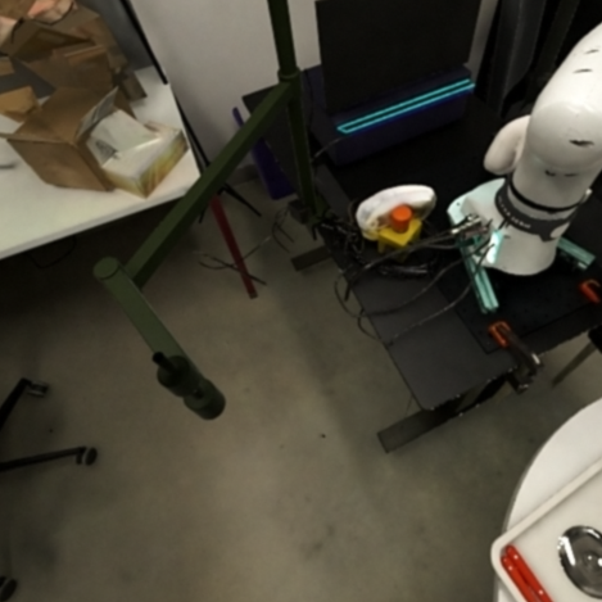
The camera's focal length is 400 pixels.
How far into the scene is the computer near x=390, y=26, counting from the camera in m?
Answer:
roughly 0.77m
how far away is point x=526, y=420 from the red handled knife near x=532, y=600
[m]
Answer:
roughly 0.92m
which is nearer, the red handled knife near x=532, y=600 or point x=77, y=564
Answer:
the red handled knife near x=532, y=600
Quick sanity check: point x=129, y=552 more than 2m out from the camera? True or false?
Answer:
false
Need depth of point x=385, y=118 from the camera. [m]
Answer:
roughly 0.93m
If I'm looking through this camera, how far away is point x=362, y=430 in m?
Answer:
roughly 1.49m
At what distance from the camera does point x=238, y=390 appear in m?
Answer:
roughly 1.62m
